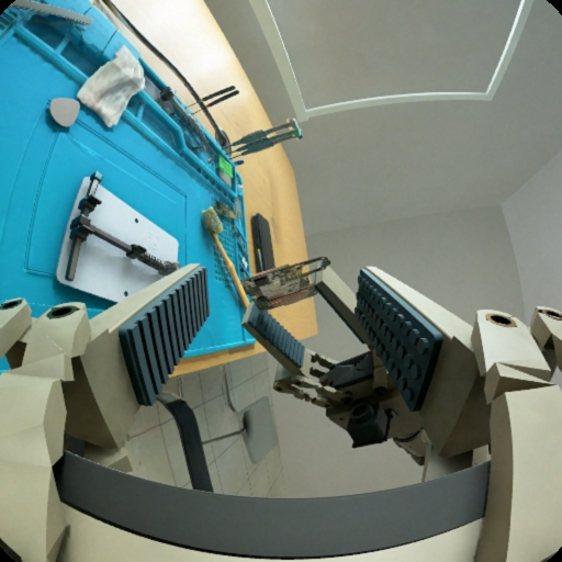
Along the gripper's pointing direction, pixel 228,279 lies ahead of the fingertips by 25.7cm.
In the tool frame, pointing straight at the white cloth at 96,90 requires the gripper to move up.
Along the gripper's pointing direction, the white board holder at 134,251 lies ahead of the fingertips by 7.6cm.
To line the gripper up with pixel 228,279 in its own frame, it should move 7.7cm left and 6.7cm down.
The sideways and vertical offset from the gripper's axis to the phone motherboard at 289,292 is 0.4cm right and 1.5cm down.
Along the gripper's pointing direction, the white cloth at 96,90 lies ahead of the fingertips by 7.8cm.
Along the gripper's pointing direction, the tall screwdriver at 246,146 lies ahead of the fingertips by 31.5cm.
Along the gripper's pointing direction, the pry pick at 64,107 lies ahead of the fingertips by 4.7cm.
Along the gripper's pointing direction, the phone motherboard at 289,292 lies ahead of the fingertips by 4.2cm.
